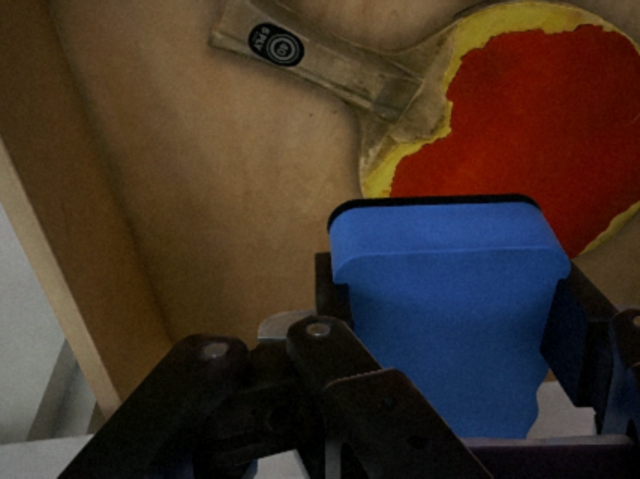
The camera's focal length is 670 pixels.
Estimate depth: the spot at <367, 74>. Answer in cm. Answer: 31.3
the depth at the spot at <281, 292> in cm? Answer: 41.6
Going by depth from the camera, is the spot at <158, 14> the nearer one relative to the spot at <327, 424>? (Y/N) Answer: N
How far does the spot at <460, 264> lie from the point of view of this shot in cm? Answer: 14.4
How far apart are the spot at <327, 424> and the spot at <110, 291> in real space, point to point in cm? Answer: 26.1
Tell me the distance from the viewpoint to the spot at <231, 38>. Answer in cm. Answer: 29.8
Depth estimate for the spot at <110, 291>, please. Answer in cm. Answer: 34.2
